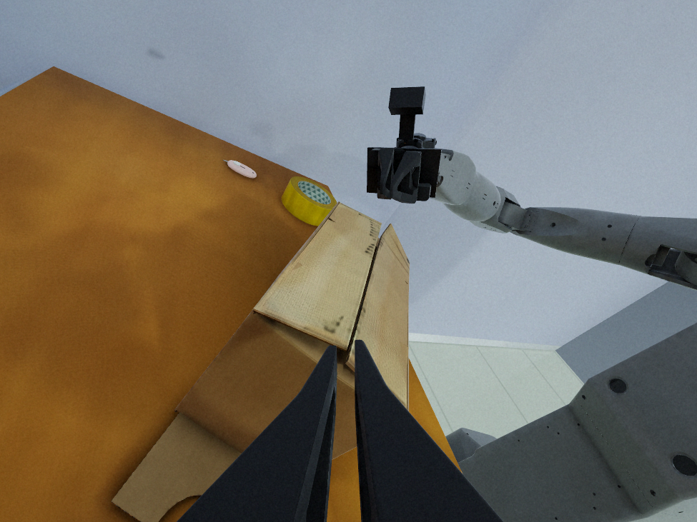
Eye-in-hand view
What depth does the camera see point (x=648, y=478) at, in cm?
About 44.2 cm
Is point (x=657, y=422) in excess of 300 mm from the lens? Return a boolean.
True
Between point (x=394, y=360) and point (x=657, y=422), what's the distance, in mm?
About 549 mm
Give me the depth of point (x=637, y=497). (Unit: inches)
About 18.2 in
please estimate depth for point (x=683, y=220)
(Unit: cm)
About 57.9 cm
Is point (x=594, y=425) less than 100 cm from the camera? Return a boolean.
True
